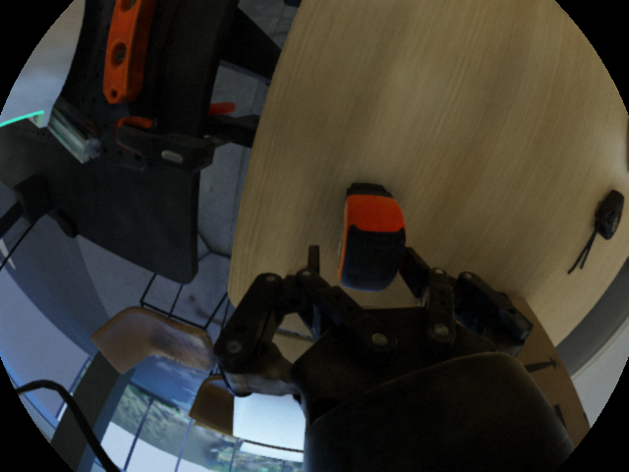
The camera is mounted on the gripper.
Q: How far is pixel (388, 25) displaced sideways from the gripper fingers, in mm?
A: It's 27 millimeters right.
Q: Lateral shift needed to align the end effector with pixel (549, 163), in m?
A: It comes to 0.240 meters right.
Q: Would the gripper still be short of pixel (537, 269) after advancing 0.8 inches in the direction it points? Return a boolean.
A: True
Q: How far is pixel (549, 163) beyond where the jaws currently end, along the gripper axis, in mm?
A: Approx. 23 millimeters.
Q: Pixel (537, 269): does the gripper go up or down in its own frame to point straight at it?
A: Move down.
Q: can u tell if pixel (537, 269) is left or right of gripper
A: Right, I think.
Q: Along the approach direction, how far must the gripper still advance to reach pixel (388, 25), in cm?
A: Pixel (388, 25) is 2.5 centimeters ahead.
